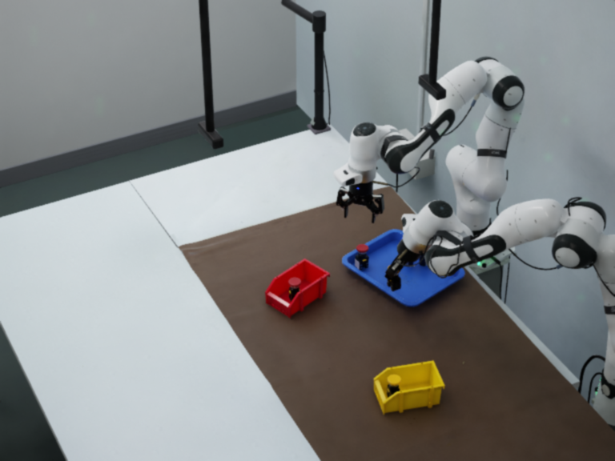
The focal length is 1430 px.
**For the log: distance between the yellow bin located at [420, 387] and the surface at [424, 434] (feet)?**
0.6ft

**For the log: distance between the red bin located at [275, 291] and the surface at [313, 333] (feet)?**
0.7ft

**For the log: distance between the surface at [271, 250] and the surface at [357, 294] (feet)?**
1.2ft

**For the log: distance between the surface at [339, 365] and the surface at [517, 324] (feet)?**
1.9ft

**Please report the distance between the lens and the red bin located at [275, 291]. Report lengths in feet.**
14.7ft

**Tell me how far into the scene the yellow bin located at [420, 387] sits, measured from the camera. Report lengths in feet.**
13.6ft

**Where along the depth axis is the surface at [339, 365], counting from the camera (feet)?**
13.9ft

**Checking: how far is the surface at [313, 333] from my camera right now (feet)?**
14.3ft

